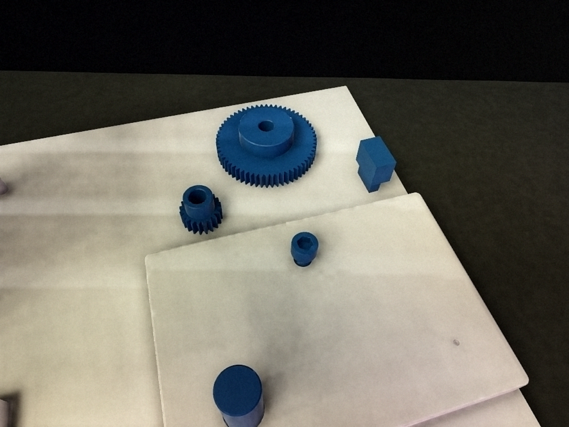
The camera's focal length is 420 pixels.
lens-to-surface at <159, 144> distance: 0.265 m
range the surface at <26, 372> to the small blue peg @ <303, 248>: 0.136 m
true distance the surface at <404, 370> to the surface at <551, 274>: 0.112 m
depth at the small blue peg @ <303, 248>: 0.197 m
the surface at <378, 298> or the surface at <95, 216> in front: the surface at <378, 298>
estimated depth of the surface at <130, 395>: 0.181 m
distance between the surface at <159, 144> and the surface at <378, 298>: 0.165 m
sensor-to-surface at <404, 370> distance: 0.177 m
